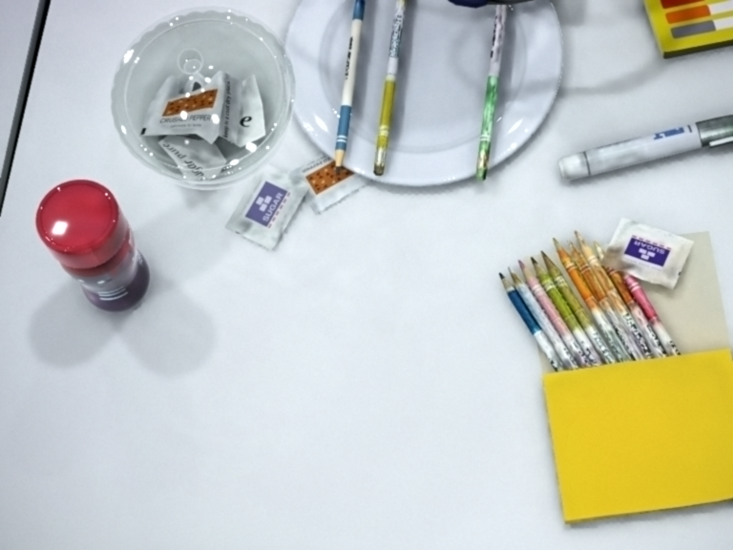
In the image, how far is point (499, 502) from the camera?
1400 millimetres

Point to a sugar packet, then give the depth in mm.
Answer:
(663, 252), 1440 mm

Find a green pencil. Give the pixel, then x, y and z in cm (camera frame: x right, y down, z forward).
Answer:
(481,173), at (7.6, -6.7, 146.2)

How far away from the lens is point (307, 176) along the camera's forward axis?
1489mm

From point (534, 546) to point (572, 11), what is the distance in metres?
0.38

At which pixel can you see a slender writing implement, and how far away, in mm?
[609, 330], 1424 mm

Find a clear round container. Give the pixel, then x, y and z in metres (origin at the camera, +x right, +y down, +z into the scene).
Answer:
[238,74], at (-0.083, -0.129, 1.434)

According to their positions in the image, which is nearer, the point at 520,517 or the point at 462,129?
the point at 520,517

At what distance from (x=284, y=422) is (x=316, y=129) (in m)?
0.20

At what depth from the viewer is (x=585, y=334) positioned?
142.6cm

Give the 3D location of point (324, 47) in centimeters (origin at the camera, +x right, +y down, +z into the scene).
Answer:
(-2.9, -15.6, 151.9)

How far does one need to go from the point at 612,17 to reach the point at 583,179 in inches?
4.79

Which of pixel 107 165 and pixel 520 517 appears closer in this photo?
pixel 520 517

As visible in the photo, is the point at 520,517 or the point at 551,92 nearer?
the point at 520,517

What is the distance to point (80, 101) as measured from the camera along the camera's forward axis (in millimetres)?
1533

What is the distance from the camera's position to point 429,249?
146.6cm

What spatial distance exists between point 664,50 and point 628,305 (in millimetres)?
181

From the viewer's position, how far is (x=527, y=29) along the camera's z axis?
150.7 centimetres

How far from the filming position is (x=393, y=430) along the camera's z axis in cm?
142.5

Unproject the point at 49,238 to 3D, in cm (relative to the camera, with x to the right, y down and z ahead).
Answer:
(-19.6, -2.3, 136.7)

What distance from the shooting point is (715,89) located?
4.873ft
